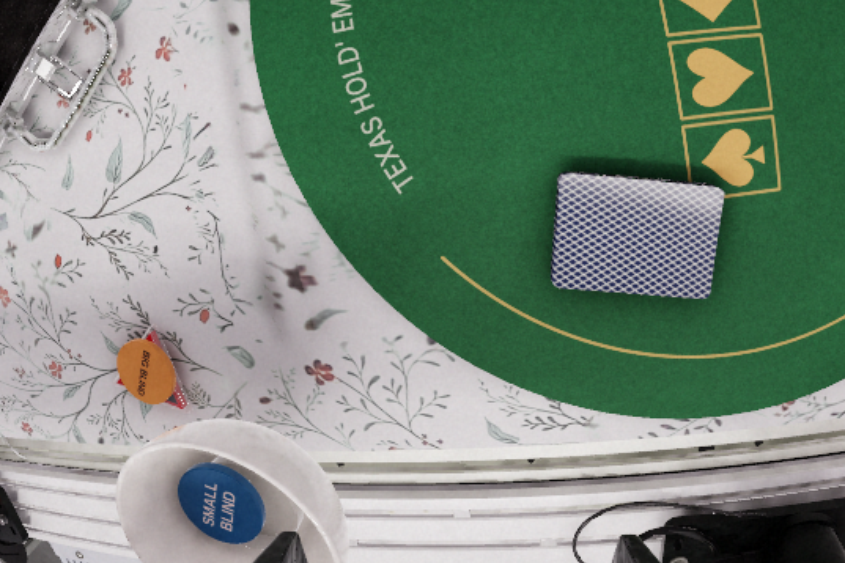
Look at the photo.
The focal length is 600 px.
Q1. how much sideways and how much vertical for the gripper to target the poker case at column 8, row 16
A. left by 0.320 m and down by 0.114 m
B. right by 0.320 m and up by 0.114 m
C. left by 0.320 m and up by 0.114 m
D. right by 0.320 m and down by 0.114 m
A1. C

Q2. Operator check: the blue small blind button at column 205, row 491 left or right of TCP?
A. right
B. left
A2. B

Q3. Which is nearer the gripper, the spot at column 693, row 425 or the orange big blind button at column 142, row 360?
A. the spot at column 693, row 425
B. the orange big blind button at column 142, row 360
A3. A

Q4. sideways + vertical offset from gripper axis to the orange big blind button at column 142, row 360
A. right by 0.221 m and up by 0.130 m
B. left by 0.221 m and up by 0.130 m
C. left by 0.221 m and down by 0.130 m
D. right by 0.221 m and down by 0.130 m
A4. C

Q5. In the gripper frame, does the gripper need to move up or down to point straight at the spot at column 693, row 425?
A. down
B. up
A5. A

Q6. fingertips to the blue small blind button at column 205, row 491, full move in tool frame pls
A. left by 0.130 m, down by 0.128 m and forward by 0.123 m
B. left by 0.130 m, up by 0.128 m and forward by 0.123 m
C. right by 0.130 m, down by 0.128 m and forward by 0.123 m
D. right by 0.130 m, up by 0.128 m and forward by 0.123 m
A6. A

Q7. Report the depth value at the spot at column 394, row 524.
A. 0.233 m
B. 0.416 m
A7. B

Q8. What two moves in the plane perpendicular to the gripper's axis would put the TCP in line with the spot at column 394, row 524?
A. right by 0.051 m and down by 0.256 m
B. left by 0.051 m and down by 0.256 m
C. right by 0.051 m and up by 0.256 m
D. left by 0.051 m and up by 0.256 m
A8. B

